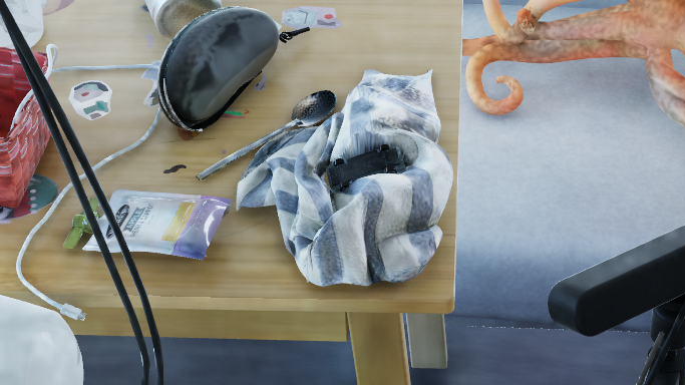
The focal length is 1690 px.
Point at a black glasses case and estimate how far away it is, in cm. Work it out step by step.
Pixel: (217, 63)
Opposite edges: (189, 23), (248, 84)
Apparent size = sqrt((248 - 189)**2 + (84 - 23)**2) = 85 px
Actual size ~ 8.3 cm
Distance from the camera = focal length * actual size / apparent size = 1690 * 8.3 / 85 = 165.0 cm
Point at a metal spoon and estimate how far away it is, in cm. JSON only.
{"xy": [310, 111], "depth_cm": 158.1}
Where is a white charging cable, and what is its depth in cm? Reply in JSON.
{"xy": [75, 315], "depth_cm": 137.4}
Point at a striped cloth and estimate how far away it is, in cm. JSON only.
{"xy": [345, 234], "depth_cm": 136.6}
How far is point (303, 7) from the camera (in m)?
1.727
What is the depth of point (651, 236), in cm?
224.1
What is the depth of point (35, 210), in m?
1.482
